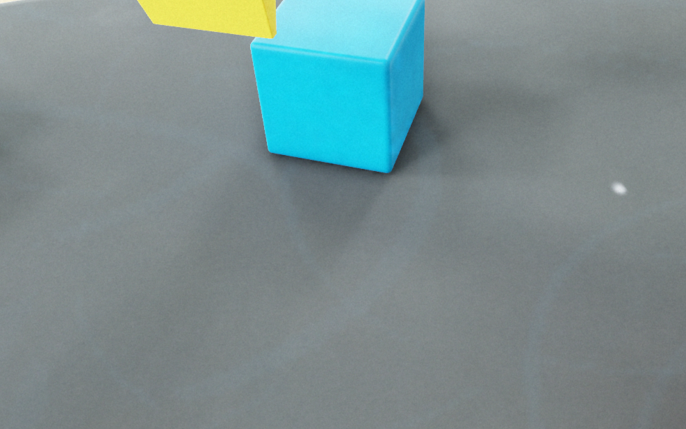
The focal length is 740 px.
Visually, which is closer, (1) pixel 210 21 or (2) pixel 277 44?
(1) pixel 210 21

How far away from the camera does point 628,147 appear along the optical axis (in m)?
0.167

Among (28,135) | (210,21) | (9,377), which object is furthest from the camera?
(28,135)

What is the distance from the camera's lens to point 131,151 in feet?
0.580

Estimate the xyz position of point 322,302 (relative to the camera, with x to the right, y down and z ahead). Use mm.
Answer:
(-4, 17, 141)

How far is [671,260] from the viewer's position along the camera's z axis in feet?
0.471

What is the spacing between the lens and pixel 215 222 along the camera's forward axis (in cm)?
15.8

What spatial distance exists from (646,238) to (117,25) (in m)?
0.158

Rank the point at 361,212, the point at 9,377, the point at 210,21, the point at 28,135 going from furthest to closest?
1. the point at 28,135
2. the point at 361,212
3. the point at 9,377
4. the point at 210,21

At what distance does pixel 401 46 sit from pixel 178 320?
7.0 centimetres

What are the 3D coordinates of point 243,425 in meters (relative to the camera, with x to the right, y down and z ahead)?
(-0.017, 0.035, 0.124)

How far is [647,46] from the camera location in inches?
7.64

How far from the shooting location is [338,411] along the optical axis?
12.5 centimetres

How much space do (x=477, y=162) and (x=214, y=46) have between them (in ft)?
0.280

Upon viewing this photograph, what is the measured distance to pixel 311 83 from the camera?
154mm

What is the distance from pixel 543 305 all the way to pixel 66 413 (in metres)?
0.087

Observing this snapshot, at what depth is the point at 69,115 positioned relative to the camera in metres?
0.189

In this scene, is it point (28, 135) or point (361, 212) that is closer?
point (361, 212)

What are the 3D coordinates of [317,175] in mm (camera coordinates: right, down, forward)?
(-6, -9, 167)

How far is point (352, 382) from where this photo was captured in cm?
12.9

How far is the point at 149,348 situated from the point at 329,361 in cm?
3.4

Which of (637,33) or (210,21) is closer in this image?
(210,21)

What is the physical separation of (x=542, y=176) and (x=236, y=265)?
0.069 metres
